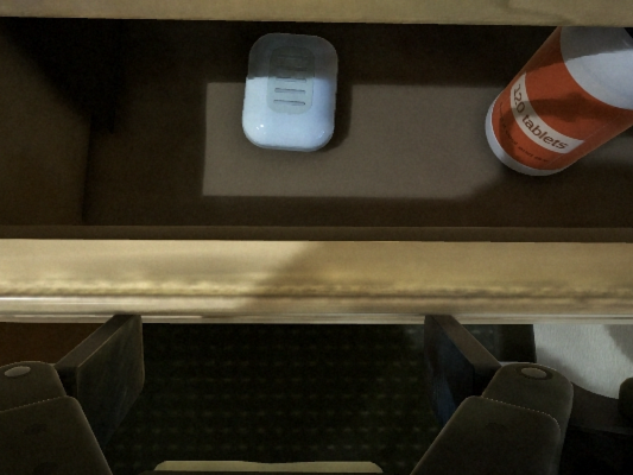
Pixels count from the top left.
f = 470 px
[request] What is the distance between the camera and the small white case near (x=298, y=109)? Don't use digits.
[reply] Two hundred twenty millimetres
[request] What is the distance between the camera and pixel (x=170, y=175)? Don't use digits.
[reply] Two hundred thirty-three millimetres
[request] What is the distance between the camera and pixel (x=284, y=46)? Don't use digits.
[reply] Two hundred twenty-six millimetres
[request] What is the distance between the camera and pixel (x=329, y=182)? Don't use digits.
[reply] Two hundred thirty-seven millimetres
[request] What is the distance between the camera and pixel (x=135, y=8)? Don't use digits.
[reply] One hundred thirteen millimetres
